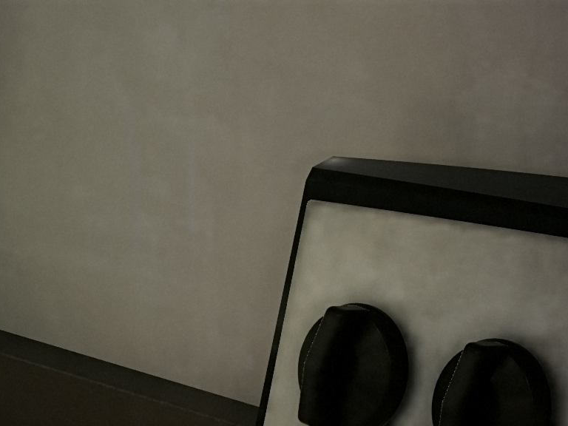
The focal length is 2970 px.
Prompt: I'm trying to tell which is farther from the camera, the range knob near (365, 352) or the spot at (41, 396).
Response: spot at (41, 396)

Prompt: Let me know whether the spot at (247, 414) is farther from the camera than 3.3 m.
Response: no

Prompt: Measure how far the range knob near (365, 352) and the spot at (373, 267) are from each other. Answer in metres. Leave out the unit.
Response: 0.04

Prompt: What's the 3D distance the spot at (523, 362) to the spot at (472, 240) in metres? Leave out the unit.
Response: 0.06

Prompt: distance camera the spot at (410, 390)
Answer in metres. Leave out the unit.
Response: 1.19

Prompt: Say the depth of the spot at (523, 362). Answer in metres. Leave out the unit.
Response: 1.15

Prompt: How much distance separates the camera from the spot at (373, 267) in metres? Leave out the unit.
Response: 1.21

